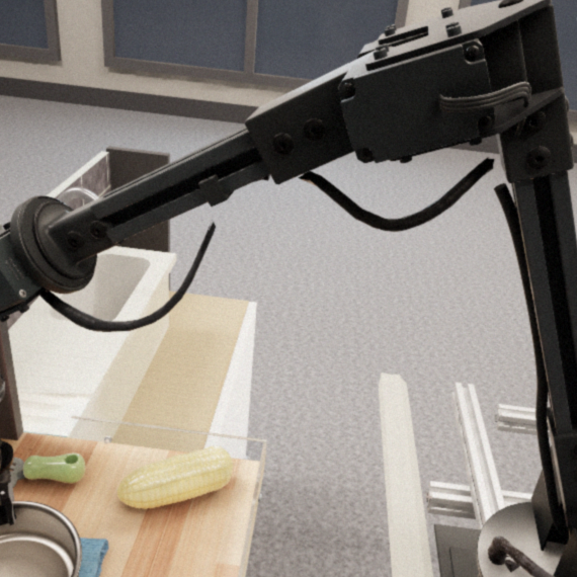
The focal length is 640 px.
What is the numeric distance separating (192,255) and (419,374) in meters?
0.858

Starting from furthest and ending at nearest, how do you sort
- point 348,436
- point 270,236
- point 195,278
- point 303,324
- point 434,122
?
1. point 270,236
2. point 195,278
3. point 303,324
4. point 348,436
5. point 434,122

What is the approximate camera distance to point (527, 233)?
0.846ft

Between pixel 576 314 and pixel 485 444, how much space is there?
1.097 ft

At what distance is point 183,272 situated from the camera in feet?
6.438

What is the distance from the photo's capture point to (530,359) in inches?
66.91

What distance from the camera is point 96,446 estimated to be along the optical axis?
536 mm

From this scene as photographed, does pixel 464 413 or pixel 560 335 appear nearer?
pixel 560 335

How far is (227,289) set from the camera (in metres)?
1.897

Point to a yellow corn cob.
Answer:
(205, 469)

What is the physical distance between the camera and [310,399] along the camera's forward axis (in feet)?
4.826

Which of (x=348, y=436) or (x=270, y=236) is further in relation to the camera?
(x=270, y=236)

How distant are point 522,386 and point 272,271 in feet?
2.712

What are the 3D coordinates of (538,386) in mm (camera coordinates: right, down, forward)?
(118, 46, 300)

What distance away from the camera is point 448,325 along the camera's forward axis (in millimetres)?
1822

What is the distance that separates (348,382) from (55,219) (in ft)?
4.220

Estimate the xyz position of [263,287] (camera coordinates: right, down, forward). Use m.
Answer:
(-0.074, -0.001, 1.922)

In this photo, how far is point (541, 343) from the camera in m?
0.284
